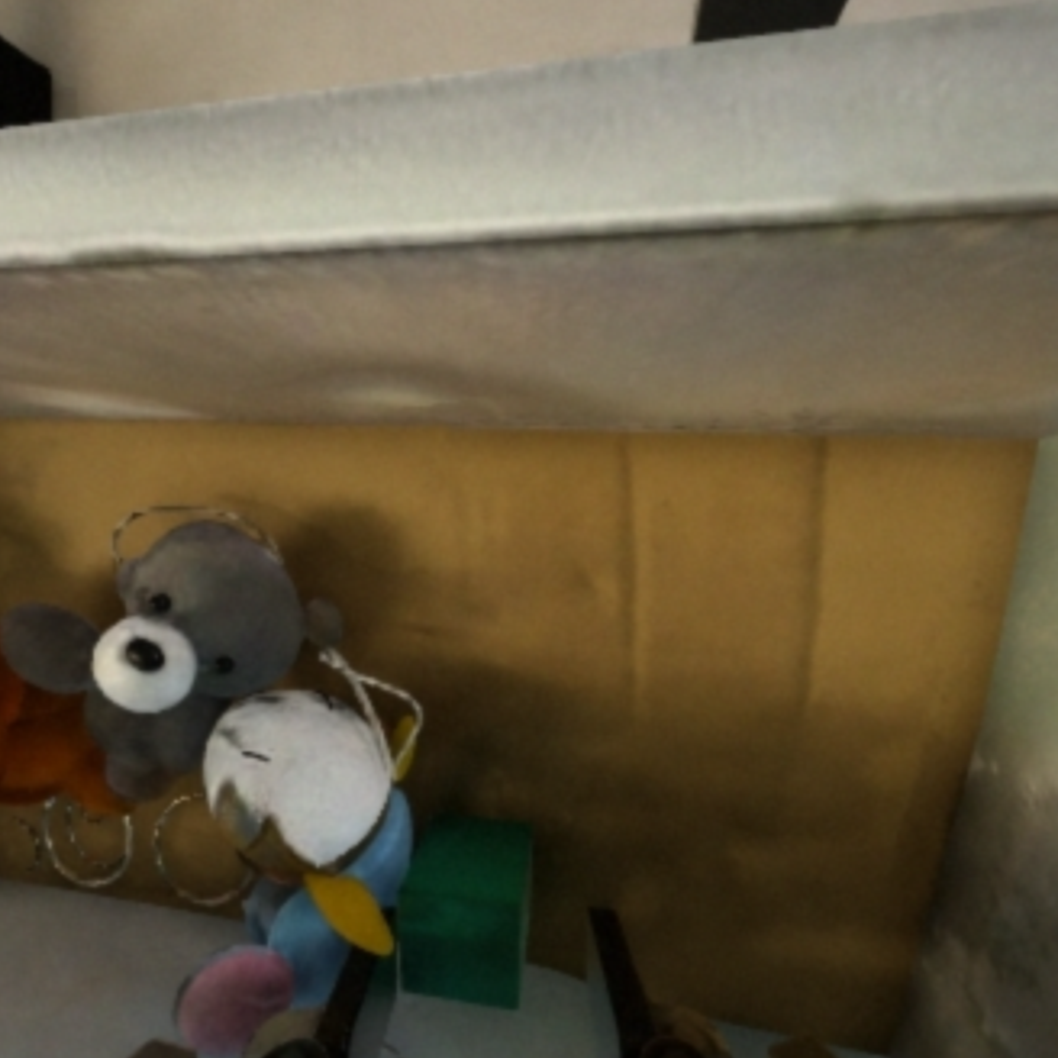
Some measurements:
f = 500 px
gripper aperture needed for the green block in millimeters?
31 millimetres
What is the distance between the camera and the green block in millimeters?
115 millimetres
